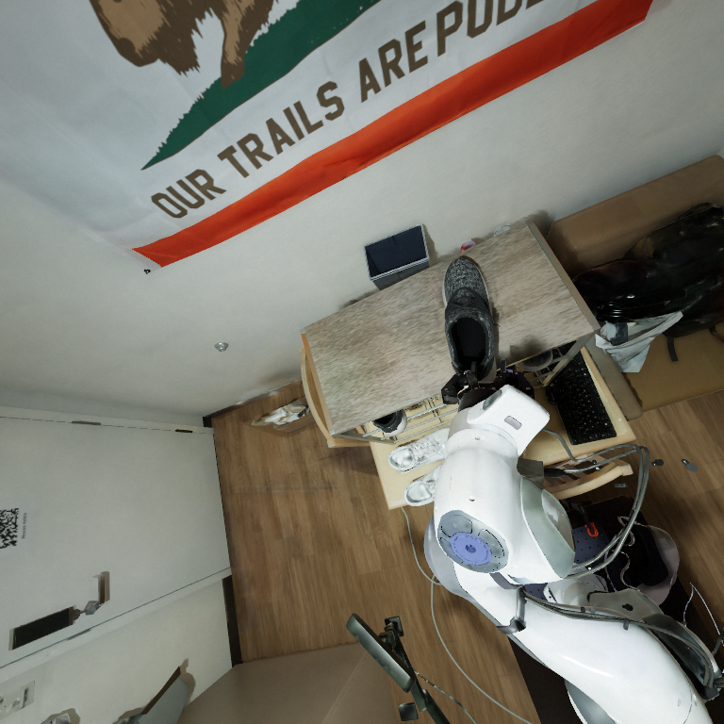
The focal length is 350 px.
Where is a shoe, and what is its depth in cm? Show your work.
Position in the image: (472, 344)
Edge pixels: (445, 321), (493, 319)
Size in the image = √((493 - 445)² + (321 - 319)²) = 48 px
Physical size ≈ 9.8 cm
Depth = focal length · physical size / size in the image = 350 · 9.8 / 48 = 71.5 cm
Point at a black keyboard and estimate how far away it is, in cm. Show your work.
Position in the image: (578, 389)
Edge pixels: (558, 411), (598, 393)
Size in the image = √((598 - 558)² + (411 - 393)²) = 44 px
Physical size ≈ 14.6 cm
Depth = focal length · physical size / size in the image = 350 · 14.6 / 44 = 116.1 cm
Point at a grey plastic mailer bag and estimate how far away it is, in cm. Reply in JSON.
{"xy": [623, 342], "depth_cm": 127.9}
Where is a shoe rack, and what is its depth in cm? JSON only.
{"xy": [364, 340], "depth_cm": 86.3}
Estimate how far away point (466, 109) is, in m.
0.87
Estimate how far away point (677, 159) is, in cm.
129.1
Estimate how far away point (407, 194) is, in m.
1.10
